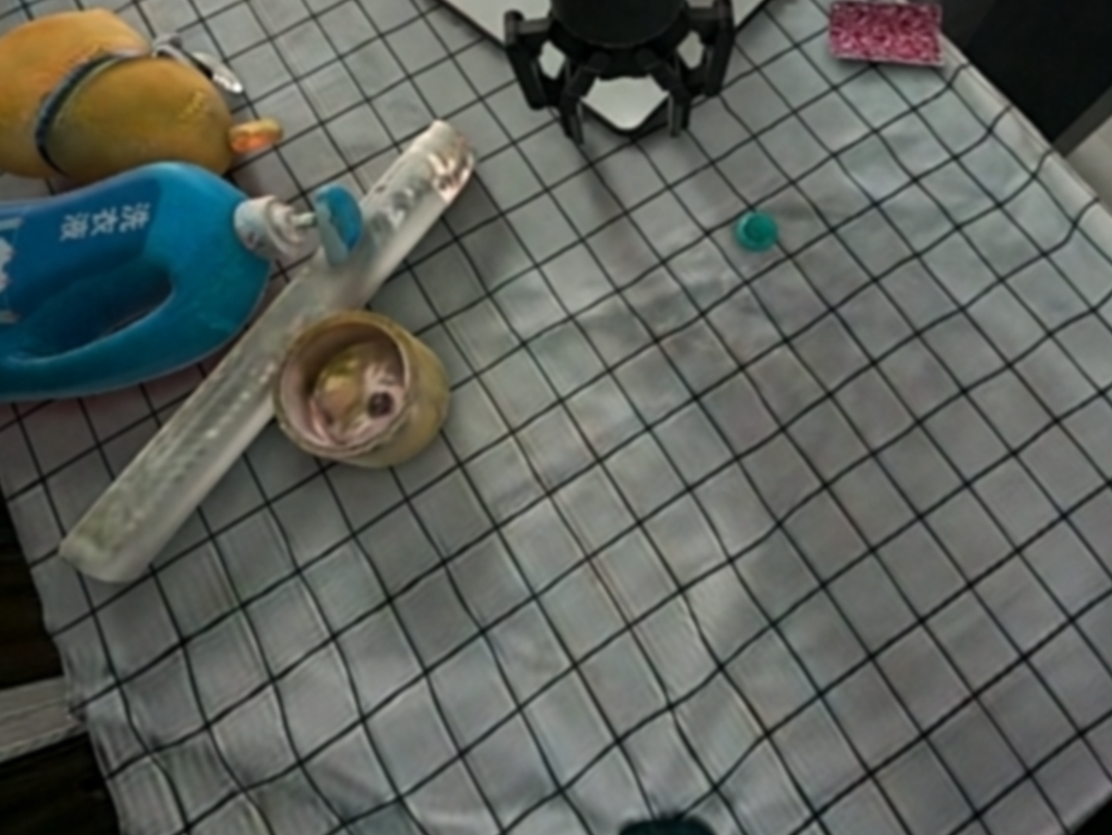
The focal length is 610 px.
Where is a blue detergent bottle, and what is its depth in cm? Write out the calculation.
Pixel: (69, 292)
Edges: (93, 184), (141, 381)
Apparent size = sqrt((141 - 93)^2 + (381 - 184)^2) = 203 px
Real size ≈ 12.1 cm
Distance = focal length * real size / apparent size = 610 * 12.1 / 203 = 36.4 cm
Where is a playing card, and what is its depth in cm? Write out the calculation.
Pixel: (857, 19)
Edges: (829, 28), (939, 35)
Apparent size = sqrt((939 - 829)^2 + (35 - 28)^2) = 110 px
Real size ≈ 8.6 cm
Distance = focal length * real size / apparent size = 610 * 8.6 / 110 = 47.7 cm
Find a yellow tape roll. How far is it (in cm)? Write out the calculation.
Pixel: (431, 401)
Edges: (289, 346), (430, 440)
Apparent size = sqrt((430 - 289)^2 + (440 - 346)^2) = 169 px
Real size ≈ 9.8 cm
Distance = focal length * real size / apparent size = 610 * 9.8 / 169 = 35.4 cm
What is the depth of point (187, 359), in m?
0.367
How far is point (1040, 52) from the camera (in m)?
0.589
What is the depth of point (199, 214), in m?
0.357
